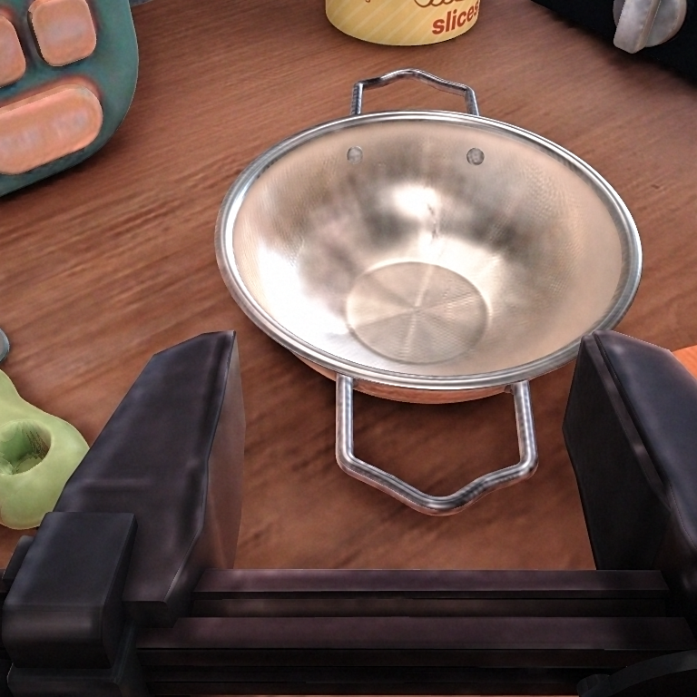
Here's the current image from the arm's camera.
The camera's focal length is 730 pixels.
| depth at the silver metal pan at (356, 231) | 21 centimetres |
| est. distance point (46, 633) to point (638, 480) | 7 centimetres |
| depth at point (131, 571) | 8 centimetres |
